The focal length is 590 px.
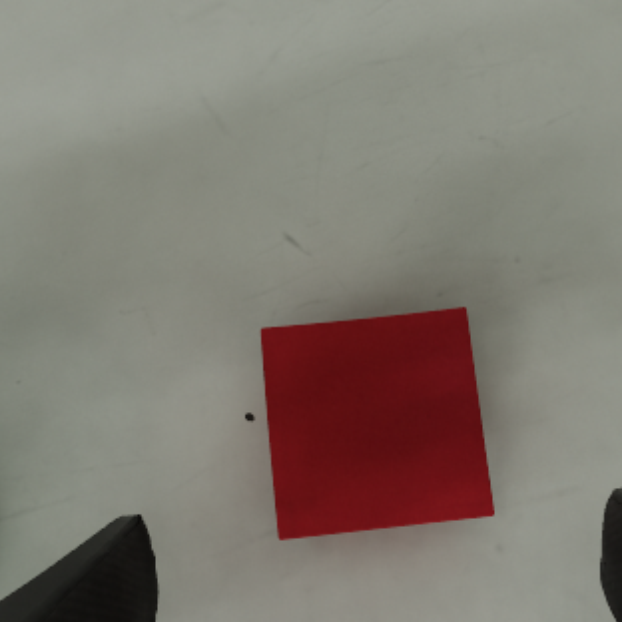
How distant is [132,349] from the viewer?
19.8cm

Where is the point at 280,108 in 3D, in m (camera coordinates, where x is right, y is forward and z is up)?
(-0.009, 0.218, 0.066)

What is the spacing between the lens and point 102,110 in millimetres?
224

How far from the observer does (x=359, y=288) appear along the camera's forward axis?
198 mm

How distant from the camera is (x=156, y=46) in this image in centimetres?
22.9

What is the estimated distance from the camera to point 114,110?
22.3 cm

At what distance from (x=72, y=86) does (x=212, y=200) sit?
6.5 cm

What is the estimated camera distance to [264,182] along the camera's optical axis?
0.692ft

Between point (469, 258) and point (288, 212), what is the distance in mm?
63

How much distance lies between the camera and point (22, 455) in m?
0.192

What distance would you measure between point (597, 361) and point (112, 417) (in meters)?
0.157

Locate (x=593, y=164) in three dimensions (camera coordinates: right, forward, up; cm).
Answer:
(9.7, 20.3, 4.7)

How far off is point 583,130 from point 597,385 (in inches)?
3.48

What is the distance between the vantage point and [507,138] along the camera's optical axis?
0.208 meters
